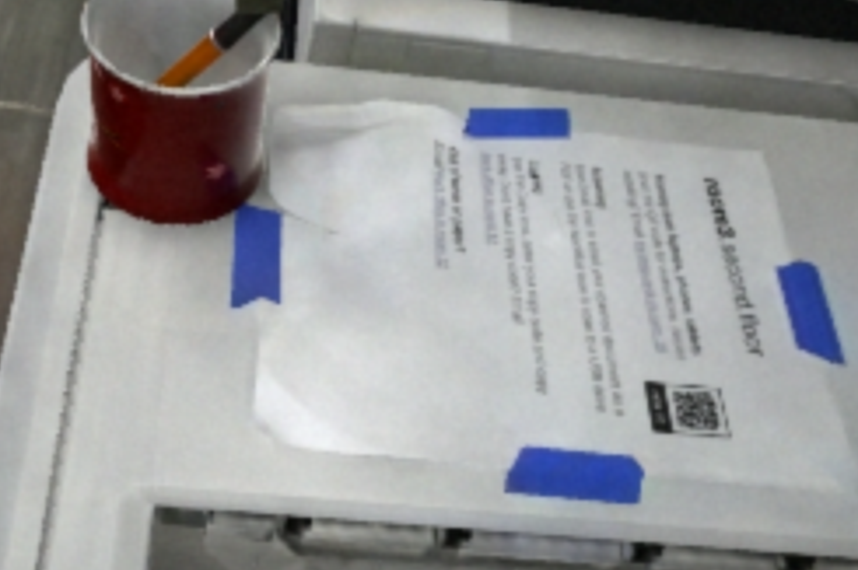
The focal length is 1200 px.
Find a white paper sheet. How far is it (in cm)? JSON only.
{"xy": [691, 361], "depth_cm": 57.9}
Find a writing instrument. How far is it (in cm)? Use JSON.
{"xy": [211, 50], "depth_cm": 57.0}
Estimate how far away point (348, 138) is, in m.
0.635
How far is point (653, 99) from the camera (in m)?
0.723
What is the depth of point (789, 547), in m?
0.526
